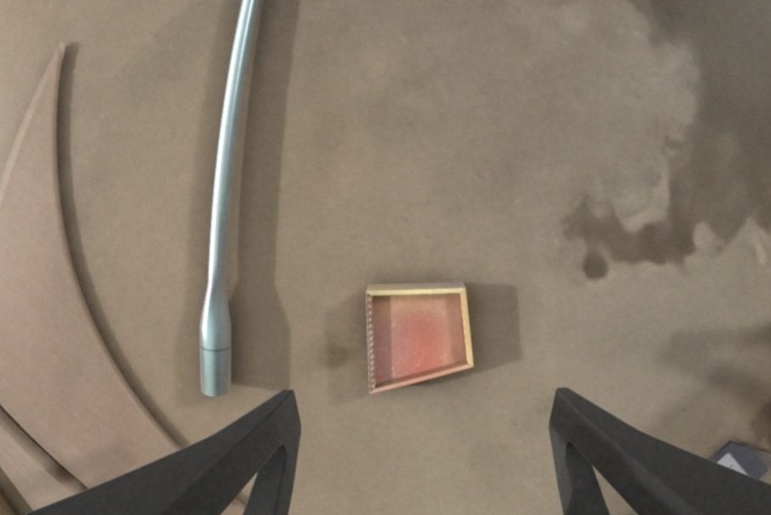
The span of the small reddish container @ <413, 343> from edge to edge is 40 mm.
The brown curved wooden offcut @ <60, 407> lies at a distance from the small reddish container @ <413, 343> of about 202 mm.
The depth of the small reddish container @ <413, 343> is 176 mm.
